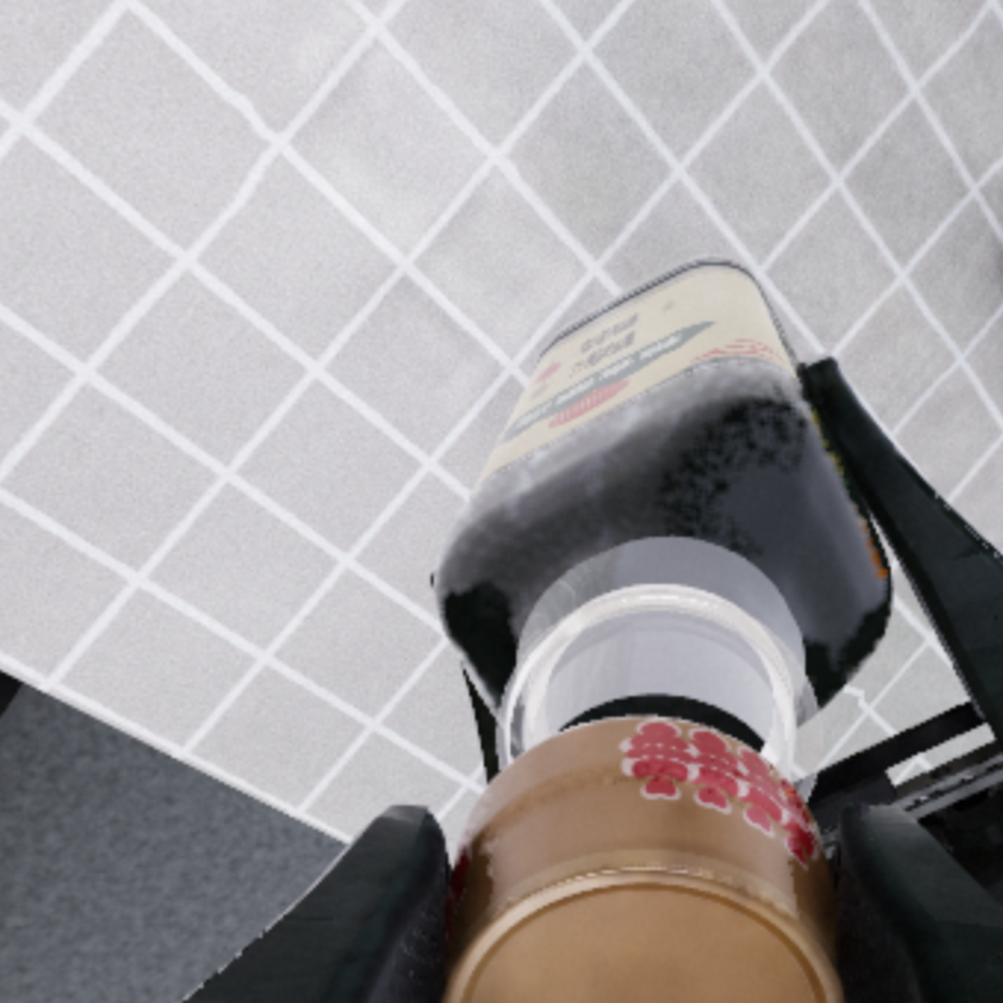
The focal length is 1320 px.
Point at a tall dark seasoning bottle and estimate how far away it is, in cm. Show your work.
Position in the image: (618, 526)
Opposite edges: (457, 654), (855, 483)
Size in the image = sqrt((855 - 457)**2 + (654 - 483)**2) = 433 px
Real size ~ 6.0 cm
Depth = focal length * real size / size in the image = 1320 * 6.0 / 433 = 18.3 cm
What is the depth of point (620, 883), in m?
0.096
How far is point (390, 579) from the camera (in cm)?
41.5
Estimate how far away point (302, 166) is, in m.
0.347
